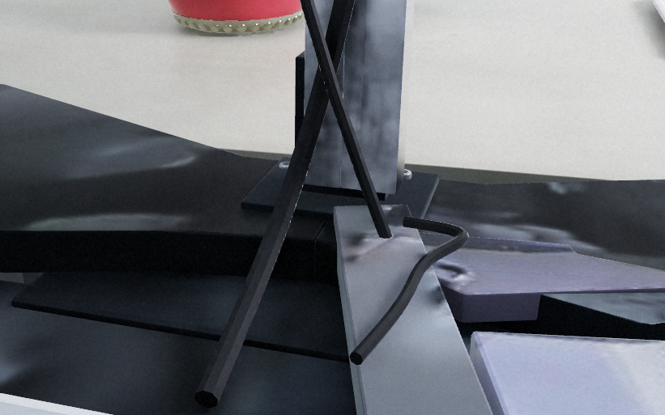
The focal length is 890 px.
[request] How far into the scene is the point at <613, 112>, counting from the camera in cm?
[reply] 58.1
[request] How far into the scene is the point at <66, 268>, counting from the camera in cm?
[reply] 35.8
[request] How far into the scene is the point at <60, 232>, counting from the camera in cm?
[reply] 35.2
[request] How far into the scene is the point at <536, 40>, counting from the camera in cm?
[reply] 76.0
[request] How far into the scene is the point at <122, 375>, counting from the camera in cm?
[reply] 29.8
